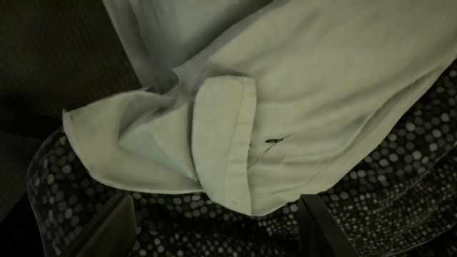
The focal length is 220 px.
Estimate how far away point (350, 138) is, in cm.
22.1
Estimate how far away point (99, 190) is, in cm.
22.5
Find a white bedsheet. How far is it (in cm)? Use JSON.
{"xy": [258, 75], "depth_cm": 19.0}
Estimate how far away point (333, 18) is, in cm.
18.3
